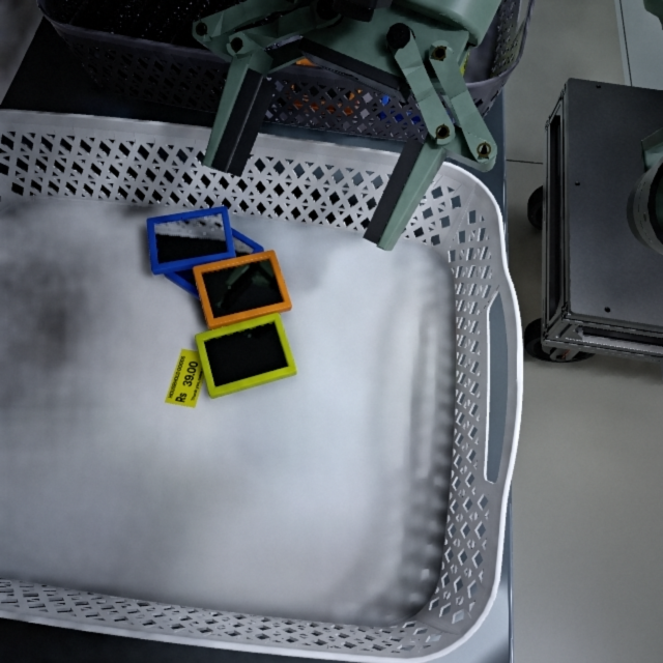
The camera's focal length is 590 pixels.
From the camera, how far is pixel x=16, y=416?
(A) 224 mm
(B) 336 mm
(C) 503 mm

B

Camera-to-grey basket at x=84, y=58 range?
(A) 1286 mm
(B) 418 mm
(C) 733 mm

B

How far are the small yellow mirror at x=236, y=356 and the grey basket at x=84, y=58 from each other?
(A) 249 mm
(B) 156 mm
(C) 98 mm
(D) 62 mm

A

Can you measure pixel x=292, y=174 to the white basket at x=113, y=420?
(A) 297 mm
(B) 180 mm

B

